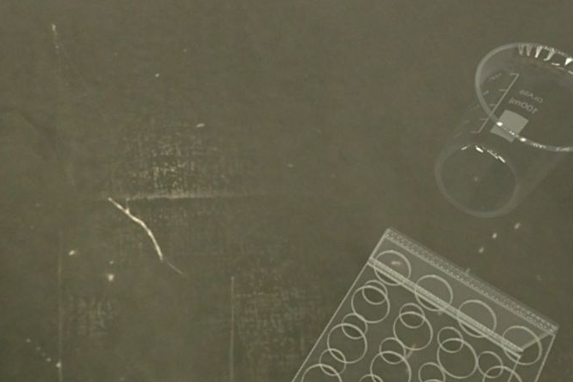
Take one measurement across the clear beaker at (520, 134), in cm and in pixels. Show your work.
True span ~ 5.3 cm
Edge pixels: (475, 76), (549, 171)
Apparent span = sqrt((549 - 475)**2 + (171 - 76)**2) = 120 px
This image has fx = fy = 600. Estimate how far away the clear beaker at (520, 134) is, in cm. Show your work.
Distance from the camera = focal length * true span / apparent span = 600 * 5.3 / 120 = 26.5 cm
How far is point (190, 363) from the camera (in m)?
0.251
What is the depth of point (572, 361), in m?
0.265
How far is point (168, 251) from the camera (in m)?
0.275
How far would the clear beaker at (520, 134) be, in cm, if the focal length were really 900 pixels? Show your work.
Distance from the camera = focal length * true span / apparent span = 900 * 5.3 / 120 = 39.8 cm
